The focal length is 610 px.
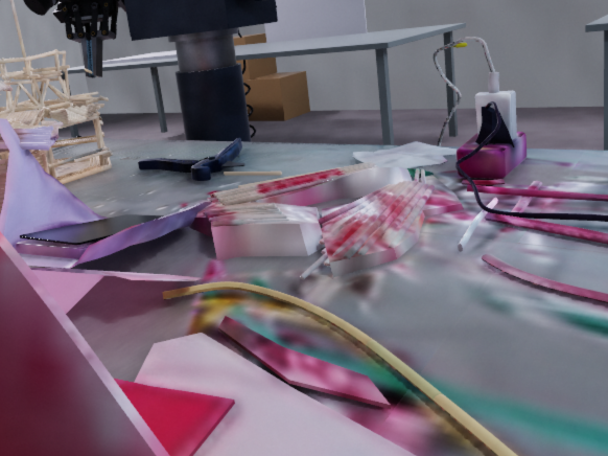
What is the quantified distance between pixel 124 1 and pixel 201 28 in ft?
0.793

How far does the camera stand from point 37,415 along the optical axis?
18.9cm

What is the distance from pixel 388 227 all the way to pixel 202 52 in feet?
2.991

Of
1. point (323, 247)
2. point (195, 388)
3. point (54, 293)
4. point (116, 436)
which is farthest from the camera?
point (323, 247)

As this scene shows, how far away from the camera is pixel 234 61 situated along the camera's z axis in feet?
4.495

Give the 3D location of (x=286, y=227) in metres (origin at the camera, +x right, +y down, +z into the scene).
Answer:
(-0.016, -0.002, 0.533)

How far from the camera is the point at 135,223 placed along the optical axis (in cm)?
58.4

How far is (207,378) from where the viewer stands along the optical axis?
0.364 metres

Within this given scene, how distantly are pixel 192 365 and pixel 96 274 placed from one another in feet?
0.366

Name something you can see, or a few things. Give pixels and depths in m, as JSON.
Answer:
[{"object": "white paper", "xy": [306, 448], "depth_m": 0.302}, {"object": "wooden stick model", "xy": [95, 161], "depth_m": 0.996}]

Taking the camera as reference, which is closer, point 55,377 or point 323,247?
point 55,377

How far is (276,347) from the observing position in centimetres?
38.7

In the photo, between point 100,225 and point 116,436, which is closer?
point 116,436

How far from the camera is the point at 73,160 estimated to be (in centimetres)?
89.6

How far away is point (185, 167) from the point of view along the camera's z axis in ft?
2.778

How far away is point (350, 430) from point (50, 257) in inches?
11.84

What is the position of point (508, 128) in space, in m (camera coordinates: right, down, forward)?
(0.229, -0.114, 0.694)

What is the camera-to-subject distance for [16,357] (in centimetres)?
19.3
